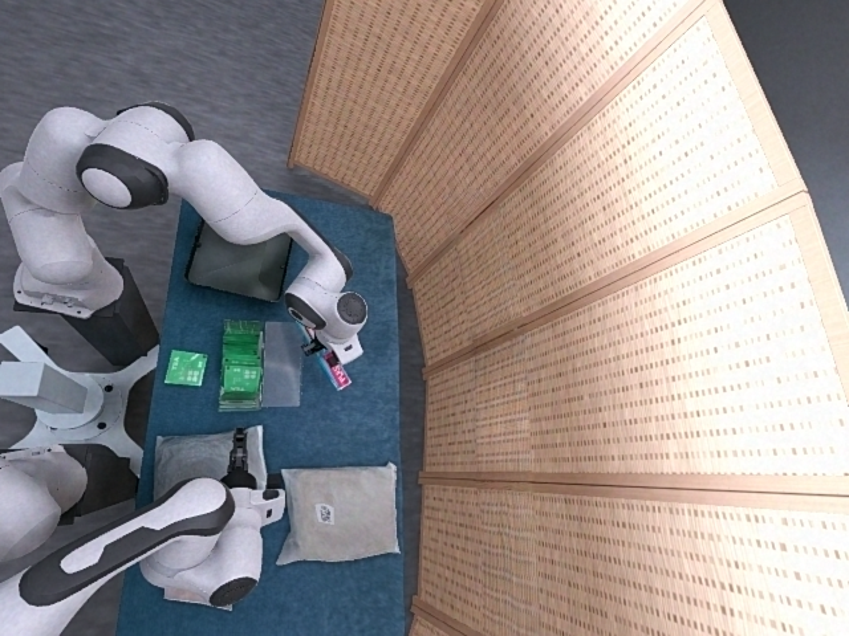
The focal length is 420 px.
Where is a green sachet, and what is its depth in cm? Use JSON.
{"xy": [185, 372], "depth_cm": 115.6}
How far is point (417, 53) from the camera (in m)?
1.580
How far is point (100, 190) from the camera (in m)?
0.631
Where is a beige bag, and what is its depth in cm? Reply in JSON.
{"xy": [324, 517], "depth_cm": 115.5}
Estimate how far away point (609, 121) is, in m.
1.161
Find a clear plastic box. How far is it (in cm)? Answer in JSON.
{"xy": [281, 357], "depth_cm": 118.8}
